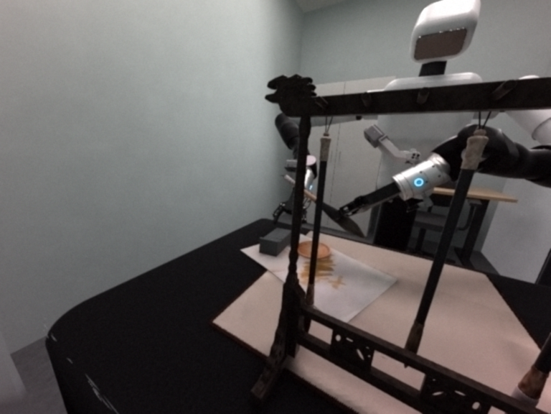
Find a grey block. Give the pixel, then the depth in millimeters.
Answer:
[267,244], 571 millimeters

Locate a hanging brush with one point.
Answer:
[318, 214]

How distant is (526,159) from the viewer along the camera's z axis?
0.377m

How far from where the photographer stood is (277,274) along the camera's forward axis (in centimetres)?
49.1

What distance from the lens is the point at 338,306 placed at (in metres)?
0.399

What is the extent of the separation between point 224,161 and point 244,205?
606mm

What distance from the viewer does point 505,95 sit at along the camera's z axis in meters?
0.137

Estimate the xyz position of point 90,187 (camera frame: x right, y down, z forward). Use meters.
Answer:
(-1.050, -0.108, 1.157)

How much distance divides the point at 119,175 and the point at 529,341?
5.673 feet

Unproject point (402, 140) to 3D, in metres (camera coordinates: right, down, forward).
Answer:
(0.423, -0.222, 0.682)

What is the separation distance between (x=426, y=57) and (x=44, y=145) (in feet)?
5.301

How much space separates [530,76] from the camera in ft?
1.820

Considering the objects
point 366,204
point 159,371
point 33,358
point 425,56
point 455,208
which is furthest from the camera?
point 33,358

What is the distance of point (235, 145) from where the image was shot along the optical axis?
210.9cm

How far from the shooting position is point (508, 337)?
0.352 meters

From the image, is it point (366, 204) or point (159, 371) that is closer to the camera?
point (159, 371)

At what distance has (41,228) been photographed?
3.358 ft

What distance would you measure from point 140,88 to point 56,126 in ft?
1.649

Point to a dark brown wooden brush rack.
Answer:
[506,95]

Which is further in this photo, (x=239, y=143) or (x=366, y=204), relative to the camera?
(x=239, y=143)
